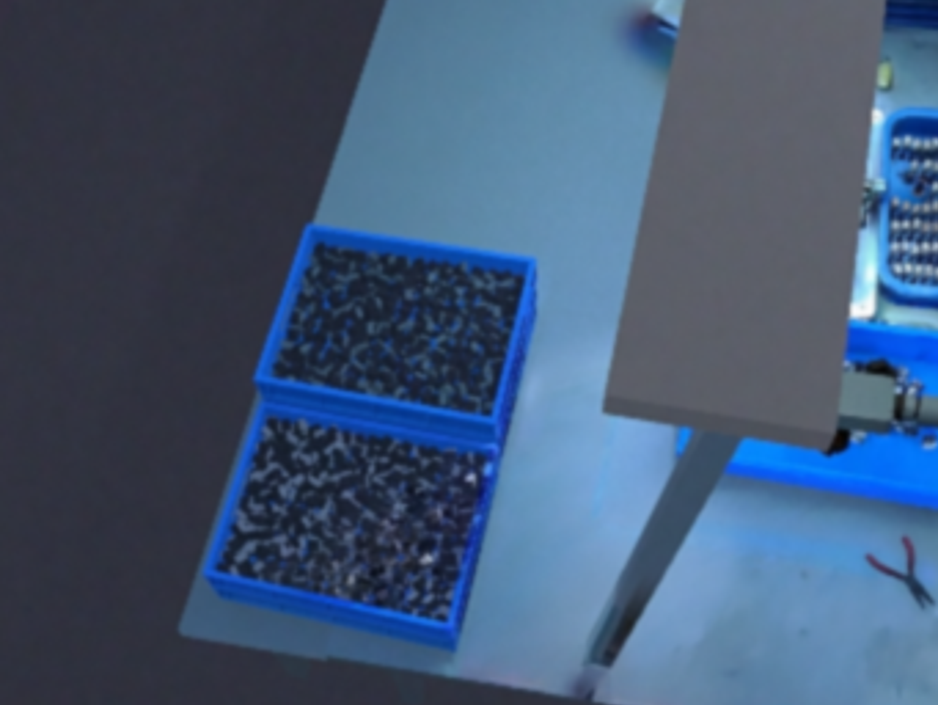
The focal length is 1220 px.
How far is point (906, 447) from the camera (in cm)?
197.4
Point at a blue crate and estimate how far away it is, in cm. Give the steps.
Pixel: (449, 629)
Opposite edges: (231, 488), (478, 544)
Size in the image = √((478 − 231)² + (544 − 488)²) = 253 px
Physical size ≈ 40.9 cm
Depth = focal length × physical size / size in the image = 1220 × 40.9 / 253 = 197.2 cm
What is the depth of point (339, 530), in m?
1.938
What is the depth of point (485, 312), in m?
2.021
